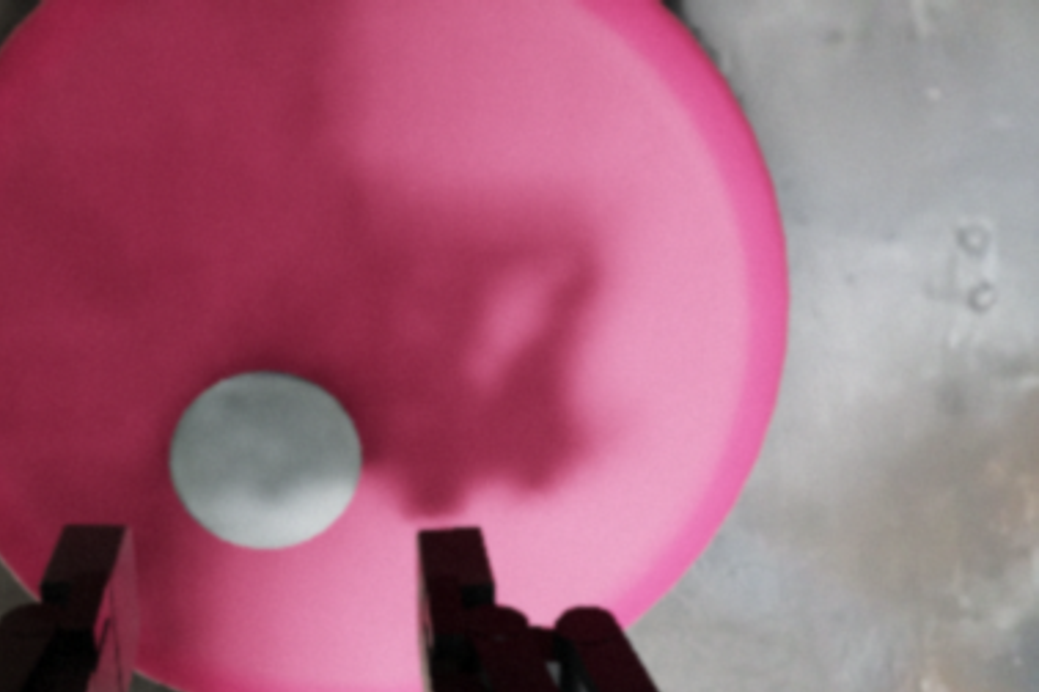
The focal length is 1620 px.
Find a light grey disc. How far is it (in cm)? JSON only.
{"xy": [287, 487], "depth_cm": 23.4}
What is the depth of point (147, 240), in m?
0.22
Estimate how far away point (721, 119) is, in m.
0.21
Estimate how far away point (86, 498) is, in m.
0.24
